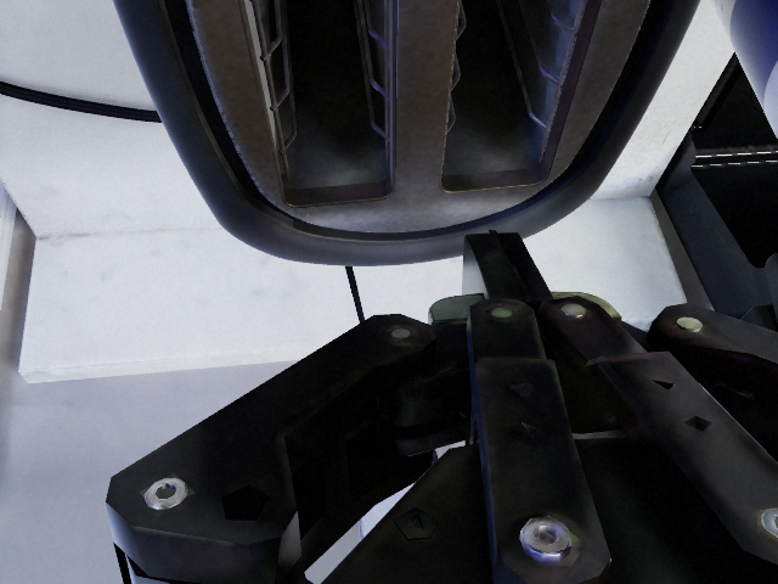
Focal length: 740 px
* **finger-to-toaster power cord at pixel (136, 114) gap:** 35 cm
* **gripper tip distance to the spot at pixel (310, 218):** 9 cm
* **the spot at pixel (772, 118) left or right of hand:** right
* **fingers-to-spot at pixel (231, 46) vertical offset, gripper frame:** 5 cm up
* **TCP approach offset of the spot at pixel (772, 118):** 13 cm
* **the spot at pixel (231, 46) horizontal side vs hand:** left
